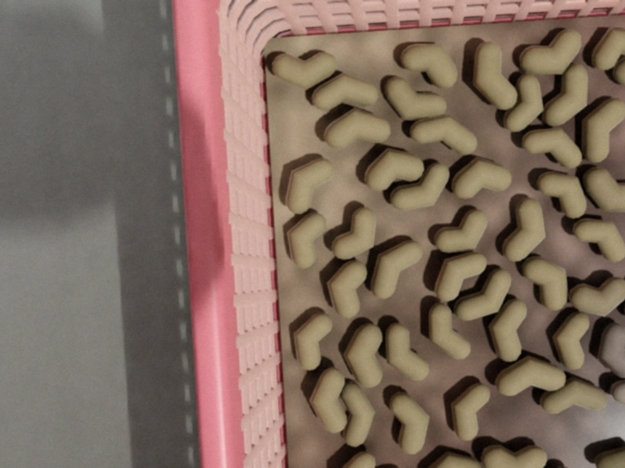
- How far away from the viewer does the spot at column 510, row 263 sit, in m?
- approx. 0.264m
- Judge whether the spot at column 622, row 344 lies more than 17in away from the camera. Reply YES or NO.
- NO
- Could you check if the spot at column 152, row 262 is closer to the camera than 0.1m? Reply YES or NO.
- NO
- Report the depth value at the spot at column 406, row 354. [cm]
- approx. 25.7cm
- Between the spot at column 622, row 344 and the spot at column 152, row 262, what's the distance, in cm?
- approx. 14.9cm
